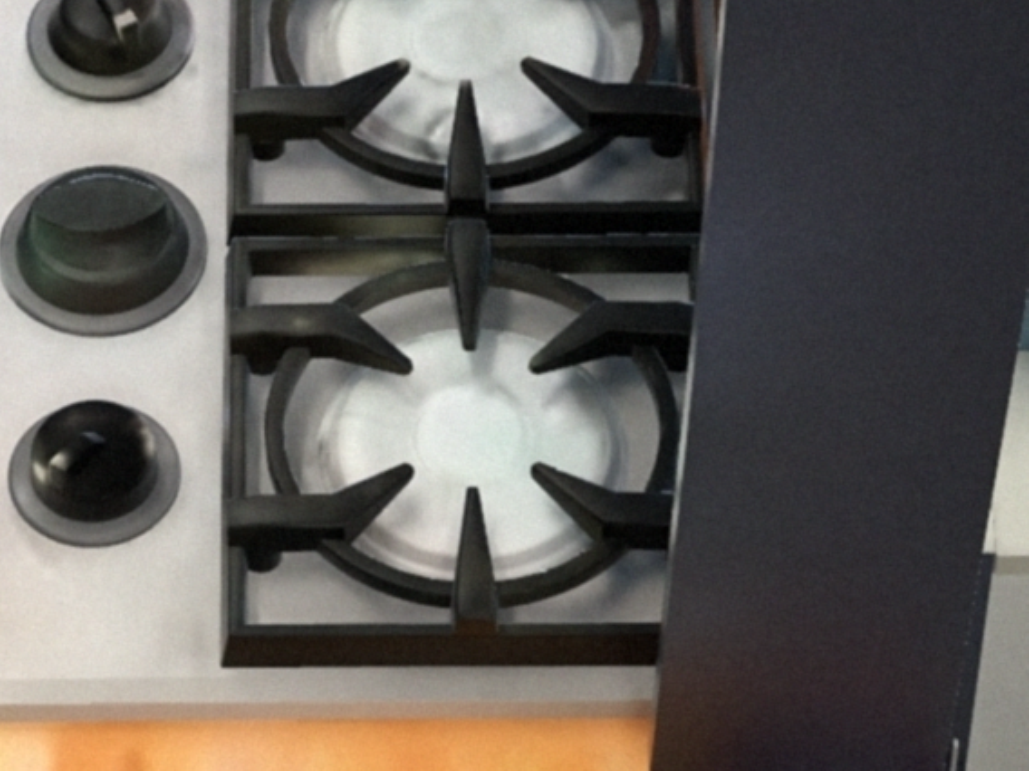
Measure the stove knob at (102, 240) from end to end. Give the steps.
Actual size ≈ 5.0 cm
Endpoints: (14, 240), (190, 240)
Size in the image = 190 - 14 = 176 px
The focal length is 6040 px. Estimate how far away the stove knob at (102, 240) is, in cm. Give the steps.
Distance = focal length * actual size / size in the image = 6040 * 5.0 / 176 = 171.6 cm
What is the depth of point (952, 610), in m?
1.565
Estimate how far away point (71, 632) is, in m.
1.655
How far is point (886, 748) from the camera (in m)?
1.619
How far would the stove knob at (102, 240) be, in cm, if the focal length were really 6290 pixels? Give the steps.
Distance = focal length * actual size / size in the image = 6290 * 5.0 / 176 = 178.7 cm
